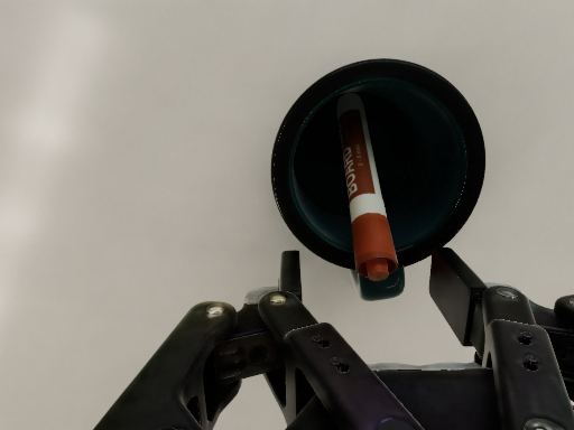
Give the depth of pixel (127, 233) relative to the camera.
About 11.9 in.
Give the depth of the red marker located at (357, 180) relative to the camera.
About 8.3 in.
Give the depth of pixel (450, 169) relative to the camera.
About 8.3 in.
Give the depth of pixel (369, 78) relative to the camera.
About 7.2 in.
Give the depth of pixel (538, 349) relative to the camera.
About 3.4 in.
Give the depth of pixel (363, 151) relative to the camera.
About 8.7 in.
